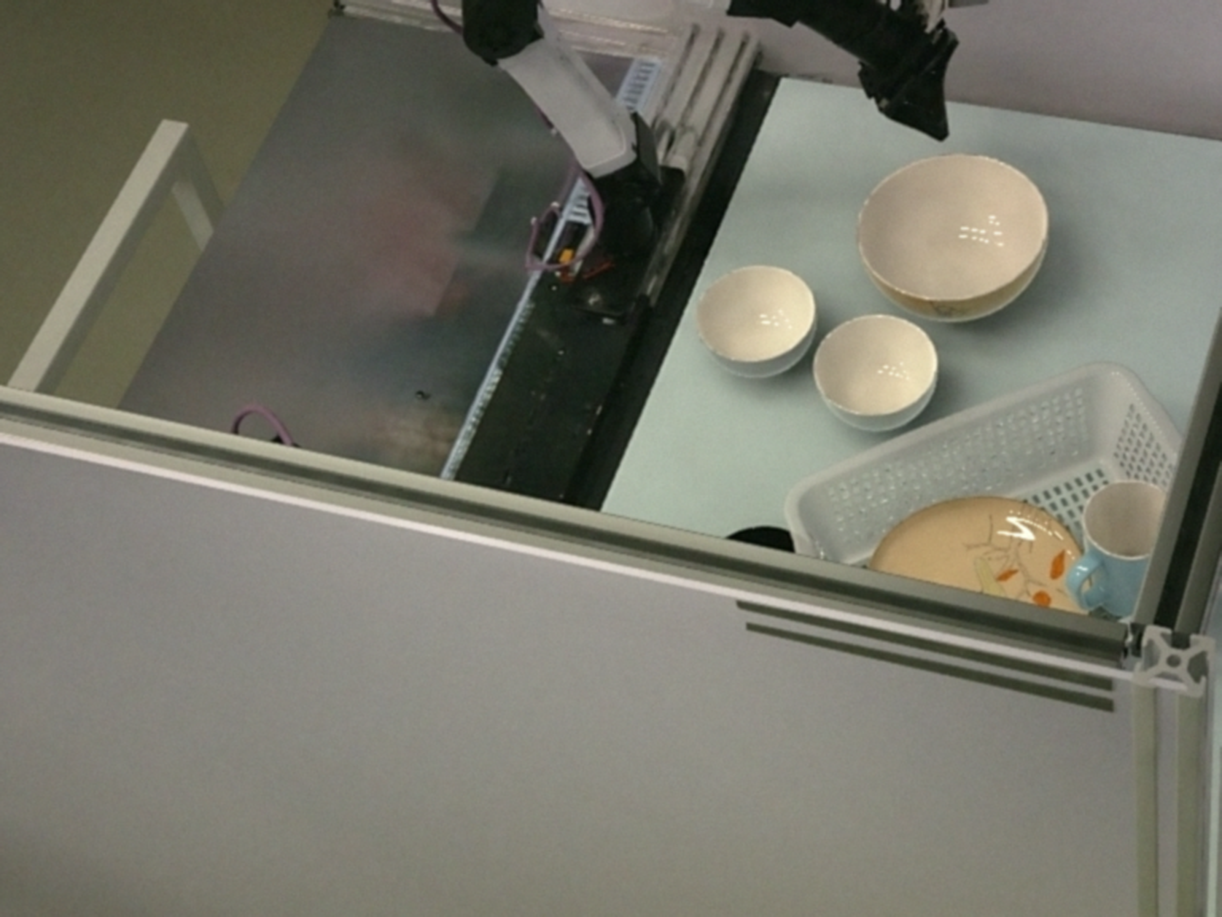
Do you know how wide the large bowl at (941,218) is? In metres, please. Tell me briefly. Answer: Around 0.19 m, I'd say.
How wide is the small white bowl at (890,376), so I know how far to open the claw? In metres, please. Answer in a sentence. Answer: I'd put it at 0.12 m.
what depth is the white plastic basket at (812,529) at
In metres, please. Tell me briefly. Answer: Approximately 2.22 m.
